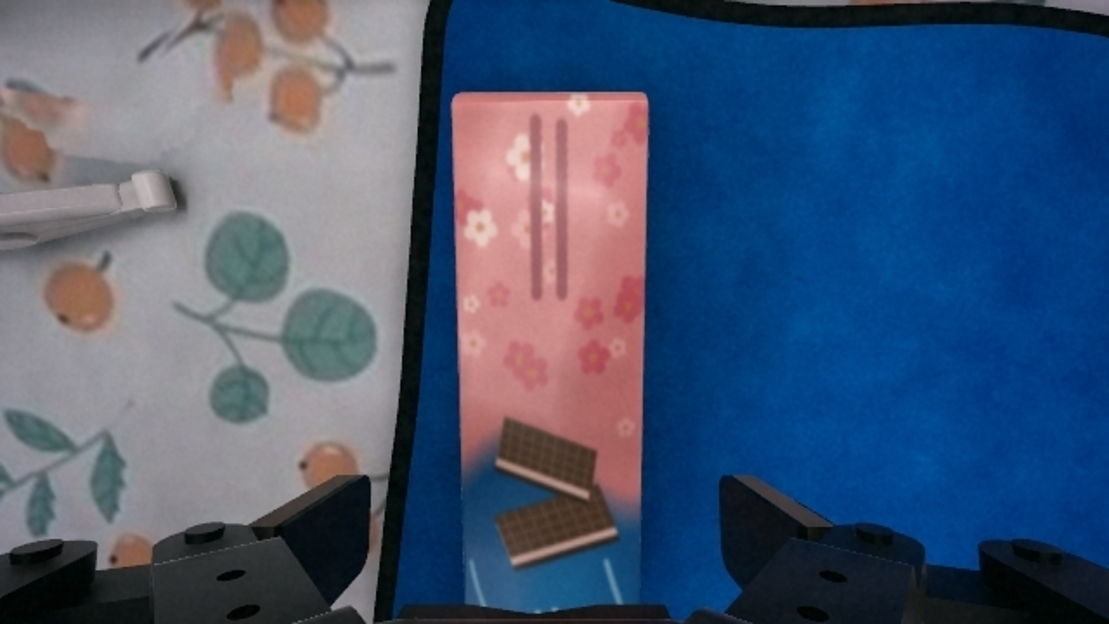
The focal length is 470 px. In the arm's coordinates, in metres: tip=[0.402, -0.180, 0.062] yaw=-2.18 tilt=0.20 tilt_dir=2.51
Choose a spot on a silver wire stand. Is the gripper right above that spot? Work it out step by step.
Silver wire stand: pixel (82, 201)
Spot straight below the gripper: (545, 500)
Error right in the image ≈ -0.152 m
Error up in the image ≈ 0.082 m
Image right, in the arm's axes = (cos(yaw), sin(yaw)) = (cos(-2.18), sin(-2.18)) = (-0.572, -0.820)
Image up, in the arm's axes = (-sin(yaw), cos(yaw)) = (0.820, -0.572)
Move = error right × image right + error up × image up = -0.152 × (-0.572, -0.820) + 0.082 × (0.820, -0.572) = (0.154, 0.078) m
Goal = tip + move = (0.402, -0.180) + (0.154, 0.078) = (0.556, -0.102) m
Distance to move = √(0.154² + 0.078²) = 0.173 m
Lined up (within 0.02 m)? 0.173 ≥ 0.02, so no
